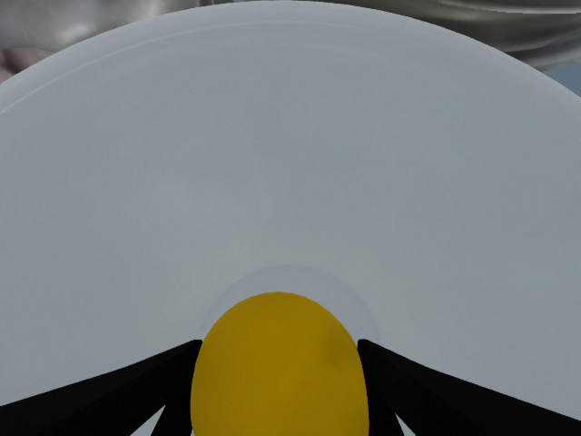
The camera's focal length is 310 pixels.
(1) Range to point (519, 77), in centimeters? No need to be exact. Number only.
Solution: 7
(2) hey which is further back, point (528, 5) or point (385, 158)
Solution: point (385, 158)
(3) camera to point (109, 213) distance pls
(in centimeters) No need to be exact. Number only.
Solution: 9
(4) Quick one: depth of point (442, 188), in centimeters? No need to be exact. Number only.
Solution: 9
(5) distance from camera to point (531, 293), in centimeters? No need to be exact. Number only.
Solution: 9
(6) Estimate depth: point (498, 306). (in centimeters) No need to be exact. Number only.
Solution: 9
